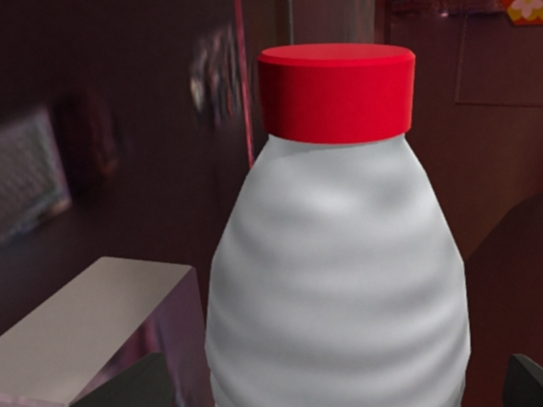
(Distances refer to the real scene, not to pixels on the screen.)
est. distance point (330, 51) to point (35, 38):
16.0 centimetres
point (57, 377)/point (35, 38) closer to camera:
Point (57, 377)
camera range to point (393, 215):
8.3 centimetres
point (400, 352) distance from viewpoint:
8.2 centimetres
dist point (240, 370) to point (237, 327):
0.9 centimetres
